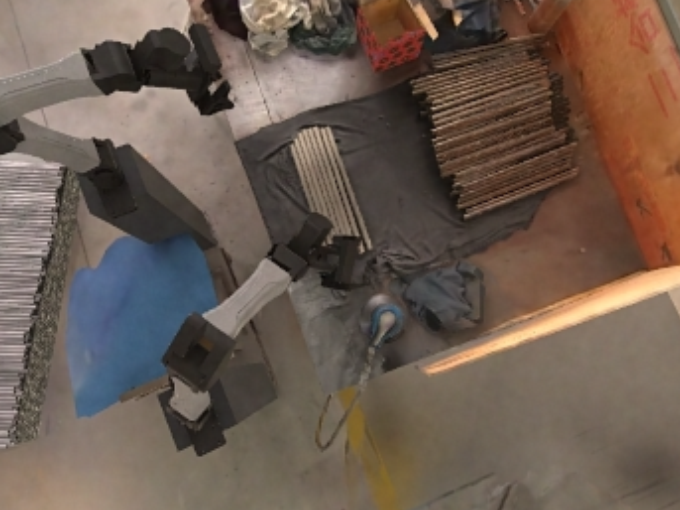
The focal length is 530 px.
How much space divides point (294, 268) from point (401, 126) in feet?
1.876

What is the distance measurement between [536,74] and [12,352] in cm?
172.4

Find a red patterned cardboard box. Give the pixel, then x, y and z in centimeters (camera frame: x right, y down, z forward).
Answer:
[387, 4], at (13.0, -67.1, 139.5)

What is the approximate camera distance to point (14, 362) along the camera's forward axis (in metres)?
1.726

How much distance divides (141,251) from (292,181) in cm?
64.8

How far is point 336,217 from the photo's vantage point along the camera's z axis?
1.373 metres

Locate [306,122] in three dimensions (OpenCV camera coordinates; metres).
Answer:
(-0.085, -0.353, 1.420)

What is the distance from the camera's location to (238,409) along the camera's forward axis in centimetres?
136.5

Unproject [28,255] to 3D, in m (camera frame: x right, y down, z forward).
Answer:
(-0.949, -0.002, 1.803)

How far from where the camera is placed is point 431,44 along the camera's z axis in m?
1.445

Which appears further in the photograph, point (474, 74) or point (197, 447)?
point (474, 74)

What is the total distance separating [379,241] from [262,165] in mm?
359

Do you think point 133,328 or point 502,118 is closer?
point 502,118

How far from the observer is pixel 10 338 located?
1.735 metres

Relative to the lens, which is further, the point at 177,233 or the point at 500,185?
the point at 177,233

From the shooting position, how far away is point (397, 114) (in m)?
1.420

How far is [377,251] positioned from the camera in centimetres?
135.5

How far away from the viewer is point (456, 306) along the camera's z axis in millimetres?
1277
